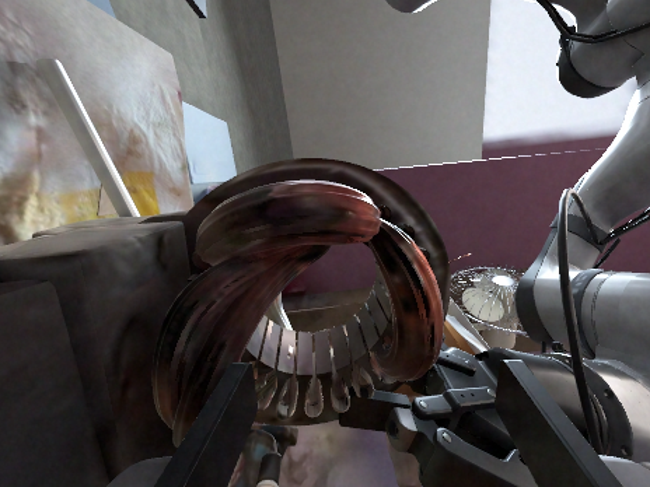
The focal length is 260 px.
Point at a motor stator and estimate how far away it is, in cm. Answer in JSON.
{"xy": [300, 213], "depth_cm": 9.2}
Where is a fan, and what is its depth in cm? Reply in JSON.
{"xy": [495, 308], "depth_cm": 97.4}
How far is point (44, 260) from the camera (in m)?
0.07
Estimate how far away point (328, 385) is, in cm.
14.7
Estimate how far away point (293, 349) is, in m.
0.16
